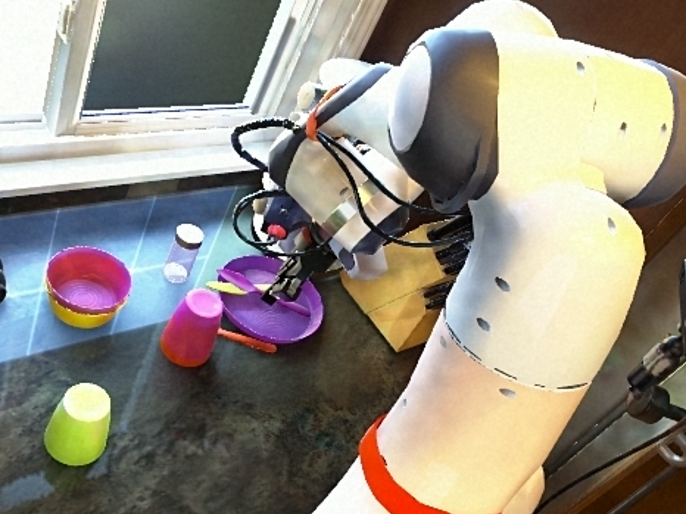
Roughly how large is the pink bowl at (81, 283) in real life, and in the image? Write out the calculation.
Real size ≈ 11.9 cm
Opposite edges: (47, 267), (128, 294)
Size in the image = sqrt((128 - 47)^2 + (294 - 267)^2) = 85 px
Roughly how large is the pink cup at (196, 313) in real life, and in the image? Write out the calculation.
Real size ≈ 10.4 cm
Opposite edges: (182, 357), (205, 288)
Size in the image = sqrt((205 - 182)^2 + (357 - 288)^2) = 73 px
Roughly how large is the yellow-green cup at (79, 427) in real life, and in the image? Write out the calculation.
Real size ≈ 10.2 cm
Opposite edges: (64, 463), (98, 387)
Size in the image = sqrt((98 - 64)^2 + (463 - 387)^2) = 83 px
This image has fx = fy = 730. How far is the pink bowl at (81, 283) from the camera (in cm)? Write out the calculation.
Depth = focal length * real size / size in the image = 730 * 11.9 / 85 = 102.2 cm
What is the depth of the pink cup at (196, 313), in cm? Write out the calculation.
Depth = focal length * real size / size in the image = 730 * 10.4 / 73 = 104.0 cm
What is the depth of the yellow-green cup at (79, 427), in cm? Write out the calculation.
Depth = focal length * real size / size in the image = 730 * 10.2 / 83 = 89.7 cm
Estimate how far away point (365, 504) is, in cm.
52.6
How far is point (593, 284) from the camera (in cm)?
42.5
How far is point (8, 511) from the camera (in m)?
0.827
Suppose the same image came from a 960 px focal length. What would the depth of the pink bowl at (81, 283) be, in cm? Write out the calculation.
Depth = focal length * real size / size in the image = 960 * 11.9 / 85 = 134.4 cm
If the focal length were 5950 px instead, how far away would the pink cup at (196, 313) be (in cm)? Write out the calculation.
Depth = focal length * real size / size in the image = 5950 * 10.4 / 73 = 847.7 cm
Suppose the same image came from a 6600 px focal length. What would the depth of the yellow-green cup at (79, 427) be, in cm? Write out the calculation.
Depth = focal length * real size / size in the image = 6600 * 10.2 / 83 = 811.1 cm
